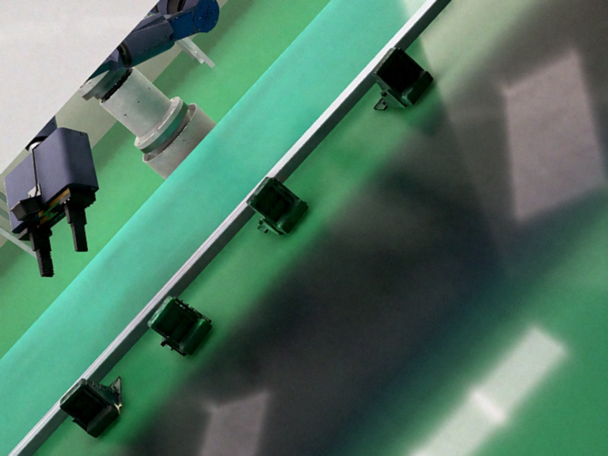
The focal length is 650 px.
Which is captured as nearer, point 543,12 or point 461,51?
point 543,12

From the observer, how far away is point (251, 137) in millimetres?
1062

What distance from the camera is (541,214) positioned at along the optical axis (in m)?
0.498

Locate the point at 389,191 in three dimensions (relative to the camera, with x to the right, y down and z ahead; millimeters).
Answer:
(88, -38, 670)

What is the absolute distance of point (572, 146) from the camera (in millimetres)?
522

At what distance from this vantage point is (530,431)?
1.281 feet

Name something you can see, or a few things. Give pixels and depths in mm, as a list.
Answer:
- black l-shaped component [96, 401]: 768 mm

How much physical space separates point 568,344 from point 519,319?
0.044 meters

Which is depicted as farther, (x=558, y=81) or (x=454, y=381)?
(x=558, y=81)

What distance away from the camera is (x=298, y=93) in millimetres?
1040

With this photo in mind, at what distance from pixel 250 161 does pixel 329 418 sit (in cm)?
55.2

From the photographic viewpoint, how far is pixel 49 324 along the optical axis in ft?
3.839

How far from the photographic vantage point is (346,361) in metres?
0.547

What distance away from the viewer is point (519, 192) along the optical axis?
531 mm

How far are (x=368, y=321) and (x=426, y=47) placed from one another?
418 millimetres

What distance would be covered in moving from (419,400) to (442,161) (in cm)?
26.0

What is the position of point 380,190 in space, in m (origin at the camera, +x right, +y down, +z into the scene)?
(0.081, -0.040, 0.682)

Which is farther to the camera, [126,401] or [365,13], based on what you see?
[365,13]
